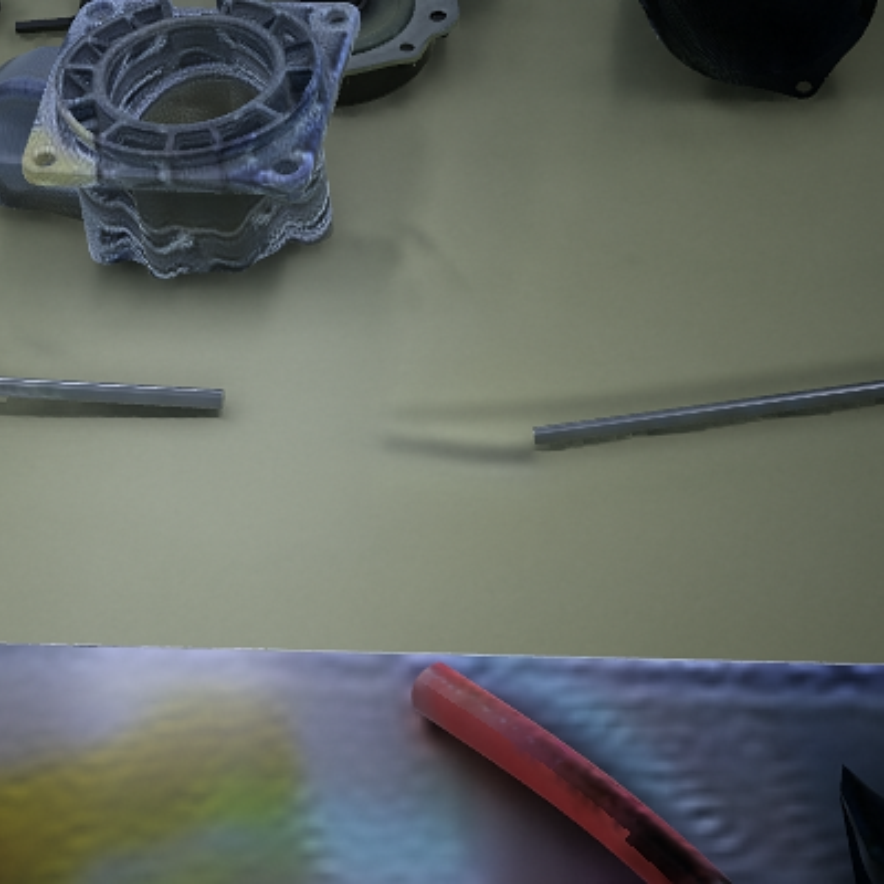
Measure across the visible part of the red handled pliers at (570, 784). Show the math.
Real size: about 1.3 cm
Endpoints: (555, 806), (589, 760)
Size in pixels = sqrt((589 - 555)^2 + (806 - 760)^2) = 57 px
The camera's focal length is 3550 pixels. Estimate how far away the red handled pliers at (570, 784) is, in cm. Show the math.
Distance = focal length * real size / size in pixels = 3550 * 1.3 / 57 = 81.0 cm
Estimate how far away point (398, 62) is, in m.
1.124
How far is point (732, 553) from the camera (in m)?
0.964
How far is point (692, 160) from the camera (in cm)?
109.4
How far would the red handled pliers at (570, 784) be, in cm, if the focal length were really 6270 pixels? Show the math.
Distance = focal length * real size / size in pixels = 6270 * 1.3 / 57 = 143.0 cm
